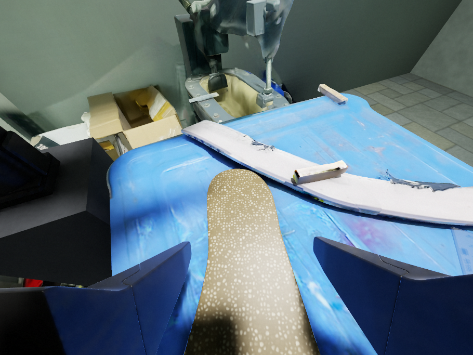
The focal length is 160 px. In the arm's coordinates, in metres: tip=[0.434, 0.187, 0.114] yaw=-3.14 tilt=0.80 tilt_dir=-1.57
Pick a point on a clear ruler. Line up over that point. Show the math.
Clear ruler: at (470, 265)
Going straight down, the gripper lands at: (250, 257)
Offset right in the picture ≈ 0.182 m
Offset up in the picture ≈ -0.009 m
Picture right, in the arm's axes = (cos(yaw), sin(yaw)) = (cos(-3.14), sin(-3.14)) = (-1.000, -0.002)
Picture up, in the arm's axes = (-sin(yaw), cos(yaw)) = (0.002, -1.000)
Move = offset right × picture right + offset up × picture up = 0.182 × (-1.000, -0.002) + (-0.009) × (0.002, -1.000) = (-0.182, 0.009) m
New position = tip + move = (0.434, 0.187) + (-0.182, 0.009) = (0.252, 0.196) m
Length of the move = √((-0.182)² + 0.009²) = 0.182 m
Already lined up (within 0.02 m)? 0.182 ≥ 0.02, so no
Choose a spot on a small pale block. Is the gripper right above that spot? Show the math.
Small pale block: at (331, 173)
Going straight down, the gripper lands at: (250, 257)
Offset right in the picture ≈ 0.090 m
Offset up in the picture ≈ 0.081 m
Picture right, in the arm's axes = (cos(yaw), sin(yaw)) = (cos(-3.14), sin(-3.14)) = (-1.000, -0.002)
Picture up, in the arm's axes = (-sin(yaw), cos(yaw)) = (0.002, -1.000)
Move = offset right × picture right + offset up × picture up = 0.090 × (-1.000, -0.002) + 0.081 × (0.002, -1.000) = (-0.090, -0.081) m
New position = tip + move = (0.434, 0.187) + (-0.090, -0.081) = (0.344, 0.106) m
Length of the move = √((-0.090)² + (-0.081)²) = 0.121 m
Lined up (within 0.02 m)? 0.121 ≥ 0.02, so no
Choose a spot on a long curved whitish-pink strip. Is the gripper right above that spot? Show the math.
Long curved whitish-pink strip: at (464, 209)
Going straight down, the gripper lands at: (250, 257)
Offset right in the picture ≈ 0.204 m
Offset up in the picture ≈ 0.039 m
Picture right, in the arm's axes = (cos(yaw), sin(yaw)) = (cos(-3.14), sin(-3.14)) = (-1.000, -0.002)
Picture up, in the arm's axes = (-sin(yaw), cos(yaw)) = (0.002, -1.000)
Move = offset right × picture right + offset up × picture up = 0.204 × (-1.000, -0.002) + 0.039 × (0.002, -1.000) = (-0.204, -0.039) m
New position = tip + move = (0.434, 0.187) + (-0.204, -0.039) = (0.230, 0.148) m
Length of the move = √((-0.204)² + (-0.039)²) = 0.208 m
Lined up (within 0.02 m)? 0.208 ≥ 0.02, so no
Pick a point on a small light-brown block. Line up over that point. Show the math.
Small light-brown block: at (332, 93)
Going straight down, the gripper lands at: (250, 257)
Offset right in the picture ≈ 0.158 m
Offset up in the picture ≈ 0.263 m
Picture right, in the arm's axes = (cos(yaw), sin(yaw)) = (cos(-3.14), sin(-3.14)) = (-1.000, -0.002)
Picture up, in the arm's axes = (-sin(yaw), cos(yaw)) = (0.002, -1.000)
Move = offset right × picture right + offset up × picture up = 0.158 × (-1.000, -0.002) + 0.263 × (0.002, -1.000) = (-0.157, -0.263) m
New position = tip + move = (0.434, 0.187) + (-0.157, -0.263) = (0.277, -0.076) m
Length of the move = √((-0.157)² + (-0.263)²) = 0.306 m
Already lined up (within 0.02 m)? 0.306 ≥ 0.02, so no
